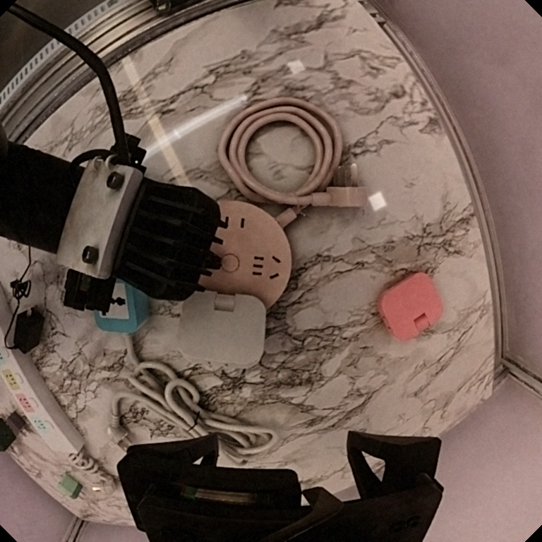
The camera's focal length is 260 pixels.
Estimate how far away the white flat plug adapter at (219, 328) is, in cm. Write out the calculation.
True size ≈ 6.5 cm
Opposite edges: (178, 324), (264, 334)
Size in the image = √((264 - 178)² + (334 - 324)²) = 87 px
Distance = focal length × true size / size in the image = 260 × 6.5 / 87 = 19.4 cm
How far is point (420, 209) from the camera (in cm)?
23.8
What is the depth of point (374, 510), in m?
0.049
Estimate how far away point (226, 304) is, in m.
0.194
